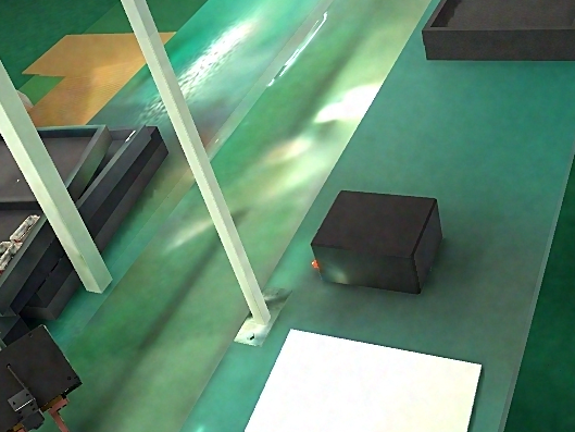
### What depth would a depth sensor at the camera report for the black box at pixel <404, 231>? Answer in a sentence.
The black box at pixel <404, 231> appears at a camera distance of 98.2 cm.

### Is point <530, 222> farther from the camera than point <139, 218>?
No

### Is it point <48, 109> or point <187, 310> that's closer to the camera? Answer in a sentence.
Of the two, point <48, 109> and point <187, 310>, the one nearest the camera is point <187, 310>.

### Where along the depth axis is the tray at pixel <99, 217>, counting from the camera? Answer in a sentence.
The tray at pixel <99, 217> is at a depth of 123.6 cm.

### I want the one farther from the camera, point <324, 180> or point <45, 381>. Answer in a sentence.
Ranking point <324, 180> and point <45, 381> by depth, the farther comes out as point <324, 180>.

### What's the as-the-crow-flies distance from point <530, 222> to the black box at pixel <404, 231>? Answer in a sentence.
The estimated distance from the black box at pixel <404, 231> to point <530, 222> is 20.0 cm.

